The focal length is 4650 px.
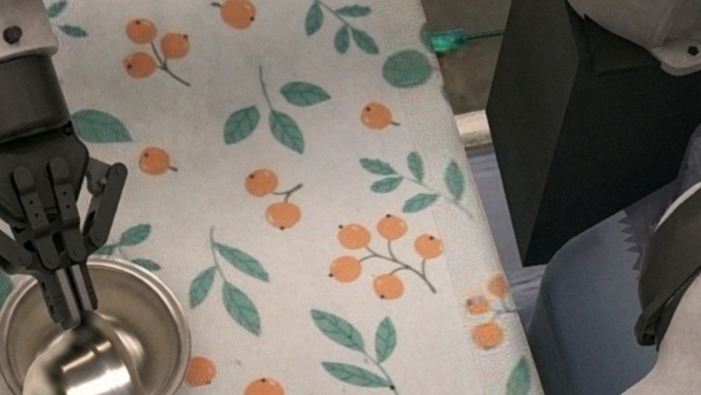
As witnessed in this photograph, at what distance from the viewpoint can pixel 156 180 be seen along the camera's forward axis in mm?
3254

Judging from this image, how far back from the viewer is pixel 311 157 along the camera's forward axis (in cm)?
327.4

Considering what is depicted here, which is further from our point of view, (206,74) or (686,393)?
(206,74)

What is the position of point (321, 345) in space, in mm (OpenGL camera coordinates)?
(-20, -102, -3207)

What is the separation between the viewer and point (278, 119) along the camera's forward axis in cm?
328.5

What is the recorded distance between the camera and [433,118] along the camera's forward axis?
129.75 inches

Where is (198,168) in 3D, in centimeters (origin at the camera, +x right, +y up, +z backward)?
(-10.7, 2.0, -326.1)

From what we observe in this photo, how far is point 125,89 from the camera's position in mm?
3285

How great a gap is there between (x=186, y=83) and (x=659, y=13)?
1.110 ft

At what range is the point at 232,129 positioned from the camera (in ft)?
10.754

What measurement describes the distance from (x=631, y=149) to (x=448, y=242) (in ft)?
0.901

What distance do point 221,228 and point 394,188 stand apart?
0.126m

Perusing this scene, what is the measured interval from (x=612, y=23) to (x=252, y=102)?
265 millimetres

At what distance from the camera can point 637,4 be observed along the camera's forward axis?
3.299m

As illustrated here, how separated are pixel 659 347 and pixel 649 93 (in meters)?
0.866

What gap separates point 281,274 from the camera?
3.229 m

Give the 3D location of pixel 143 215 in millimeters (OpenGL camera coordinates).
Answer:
(-144, -13, -3240)

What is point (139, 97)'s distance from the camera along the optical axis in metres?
3.283

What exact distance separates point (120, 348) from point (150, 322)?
0.724ft

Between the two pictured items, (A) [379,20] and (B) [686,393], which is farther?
(A) [379,20]
